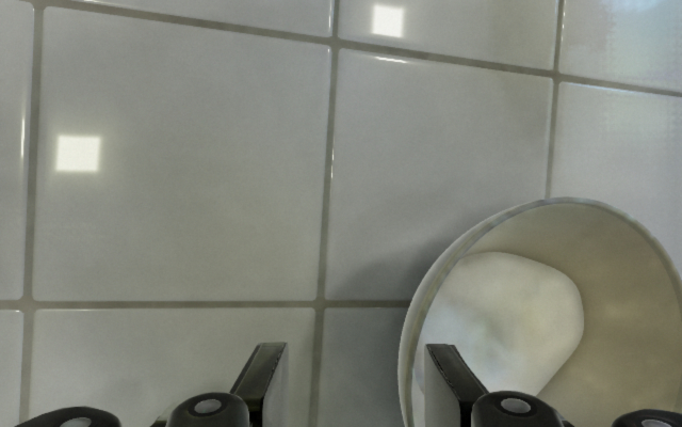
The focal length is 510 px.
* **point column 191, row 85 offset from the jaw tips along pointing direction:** 8.0 cm
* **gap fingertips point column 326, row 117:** 12.3 cm
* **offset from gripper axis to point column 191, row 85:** 6.2 cm left, 8.8 cm up
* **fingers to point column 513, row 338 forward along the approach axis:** 10.7 cm
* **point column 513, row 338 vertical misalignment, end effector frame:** 2.1 cm down
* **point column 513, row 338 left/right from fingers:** 7.6 cm right
